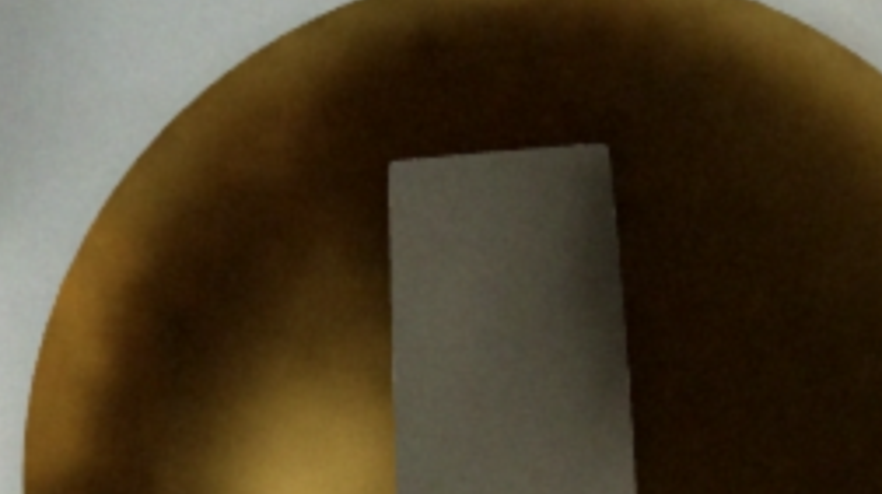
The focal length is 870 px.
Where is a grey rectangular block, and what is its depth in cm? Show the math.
Pixel: (491, 429)
Edge pixels: (392, 382), (629, 372)
Size in pixels = sqrt((629 - 392)**2 + (382 - 372)**2) = 237 px
Actual size ~ 5.3 cm
Depth = focal length * actual size / size in pixels = 870 * 5.3 / 237 = 19.5 cm
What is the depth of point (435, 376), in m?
0.19
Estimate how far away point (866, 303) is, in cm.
22.6
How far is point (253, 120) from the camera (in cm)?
26.2
